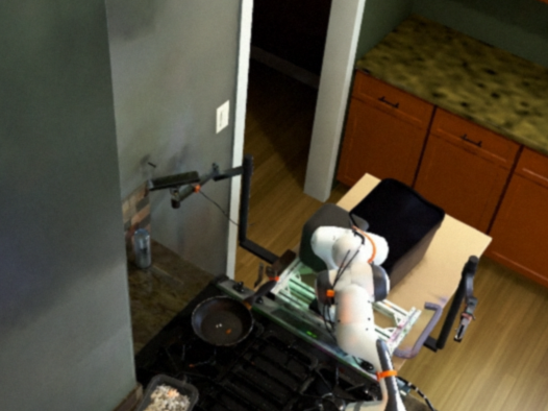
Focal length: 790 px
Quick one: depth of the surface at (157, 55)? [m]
The camera is 2.49 metres from the surface at (157, 55).
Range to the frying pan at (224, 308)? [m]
Approximately 2.69 metres.
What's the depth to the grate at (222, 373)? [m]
It's roughly 2.54 metres from the lens.
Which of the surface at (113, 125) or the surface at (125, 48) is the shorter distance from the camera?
The surface at (113, 125) is closest.
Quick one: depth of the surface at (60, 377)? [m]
The depth is 1.82 metres.
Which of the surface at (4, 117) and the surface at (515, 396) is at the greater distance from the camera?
My answer is the surface at (515, 396).
